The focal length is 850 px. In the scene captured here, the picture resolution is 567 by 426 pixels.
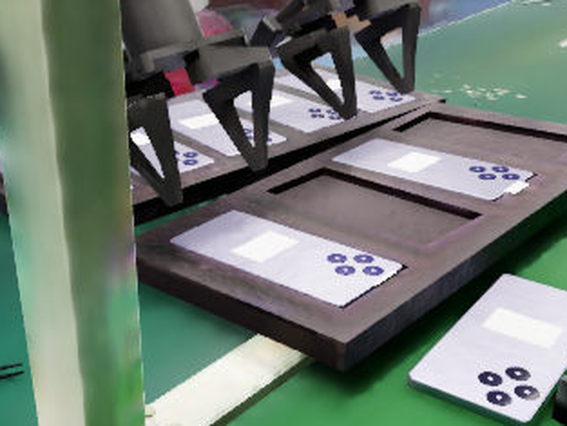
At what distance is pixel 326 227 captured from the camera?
656mm

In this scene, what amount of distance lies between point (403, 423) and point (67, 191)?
0.26 m

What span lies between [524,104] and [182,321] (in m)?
0.59

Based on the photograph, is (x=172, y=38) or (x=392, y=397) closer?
(x=392, y=397)

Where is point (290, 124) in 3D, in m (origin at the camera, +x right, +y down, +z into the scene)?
(0.006, -0.090, 0.881)

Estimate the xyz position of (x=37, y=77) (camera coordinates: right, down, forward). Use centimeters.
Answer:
(-9.4, -5.2, 31.8)

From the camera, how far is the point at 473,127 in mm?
894

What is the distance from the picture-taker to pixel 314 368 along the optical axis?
1.767ft

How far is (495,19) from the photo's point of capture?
1.41 meters

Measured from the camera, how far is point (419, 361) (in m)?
0.54

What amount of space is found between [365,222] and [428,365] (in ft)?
0.58

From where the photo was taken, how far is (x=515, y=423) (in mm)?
490

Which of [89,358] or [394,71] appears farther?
[394,71]

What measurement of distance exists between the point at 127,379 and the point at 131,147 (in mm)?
235

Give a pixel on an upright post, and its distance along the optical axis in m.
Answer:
(67, 303), 0.361 m

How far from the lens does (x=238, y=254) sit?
0.61 m

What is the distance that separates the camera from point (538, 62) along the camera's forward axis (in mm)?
1182
